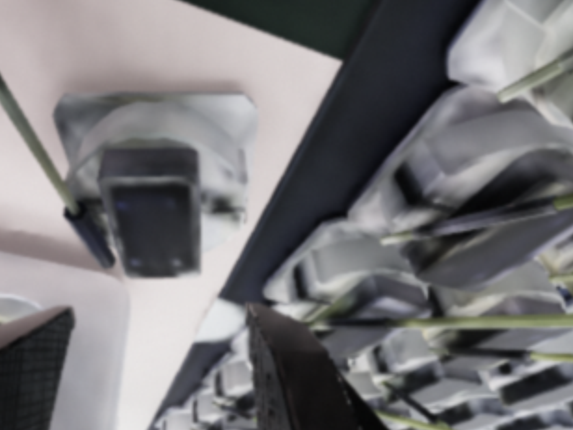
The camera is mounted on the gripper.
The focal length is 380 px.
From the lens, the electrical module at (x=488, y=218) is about 3.6 inches away.
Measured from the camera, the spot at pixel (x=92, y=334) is 4.2 inches away.
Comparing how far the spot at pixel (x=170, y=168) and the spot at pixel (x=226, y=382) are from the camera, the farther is the spot at pixel (x=226, y=382).
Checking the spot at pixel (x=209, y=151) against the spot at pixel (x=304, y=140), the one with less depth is the spot at pixel (x=209, y=151).
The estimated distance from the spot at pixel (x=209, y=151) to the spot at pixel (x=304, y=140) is 1.2 inches.
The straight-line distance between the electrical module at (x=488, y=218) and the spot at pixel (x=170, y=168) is 2.6 inches.
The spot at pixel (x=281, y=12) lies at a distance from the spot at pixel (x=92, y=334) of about 4.0 inches.
